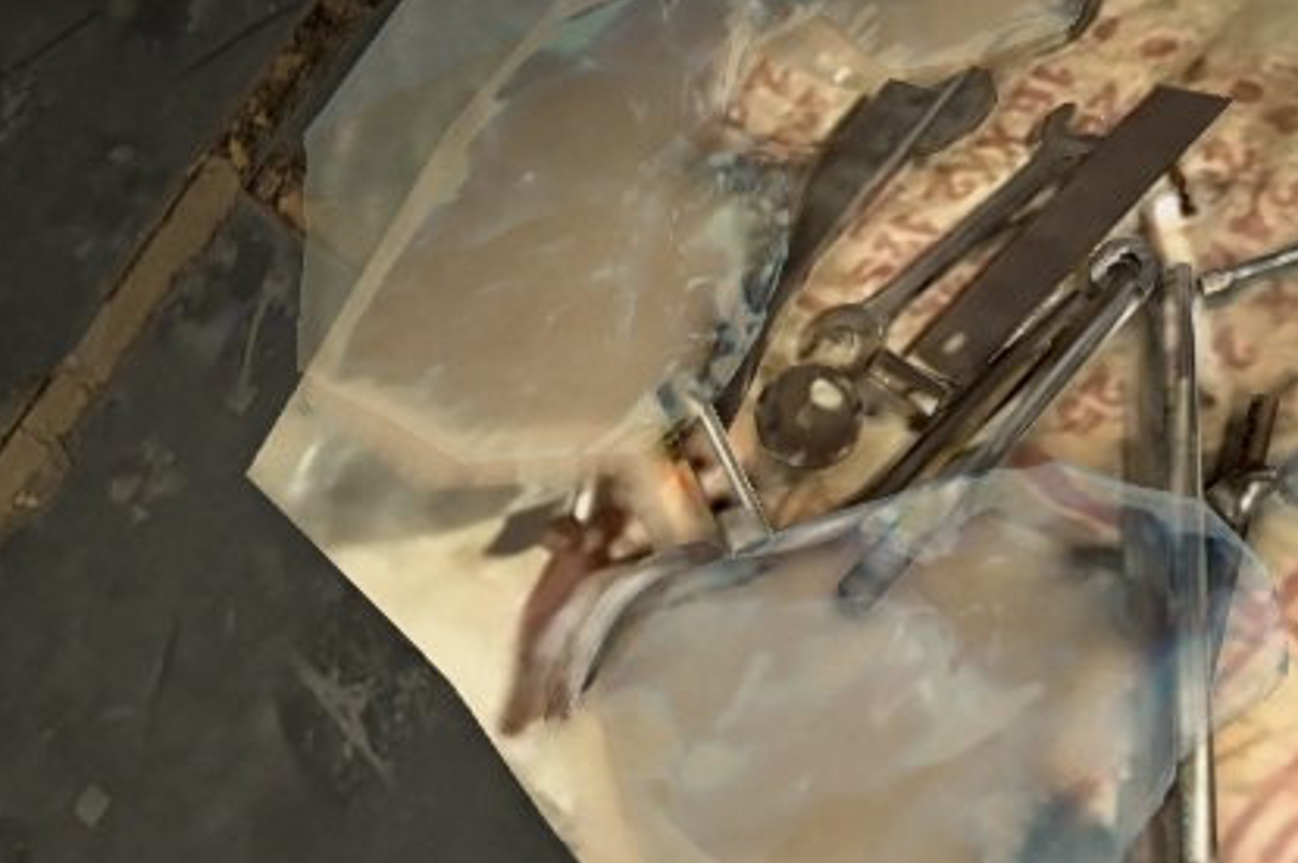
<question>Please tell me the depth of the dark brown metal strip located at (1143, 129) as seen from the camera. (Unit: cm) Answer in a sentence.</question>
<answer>That's 47.8 cm.</answer>
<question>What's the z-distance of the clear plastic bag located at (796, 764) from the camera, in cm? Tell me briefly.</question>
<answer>Estimated at 41.4 cm.</answer>
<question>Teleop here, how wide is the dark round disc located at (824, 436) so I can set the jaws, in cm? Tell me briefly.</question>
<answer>Maybe 4.4 cm.</answer>
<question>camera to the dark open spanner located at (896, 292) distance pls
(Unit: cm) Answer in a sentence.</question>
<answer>It's 49.1 cm away.</answer>
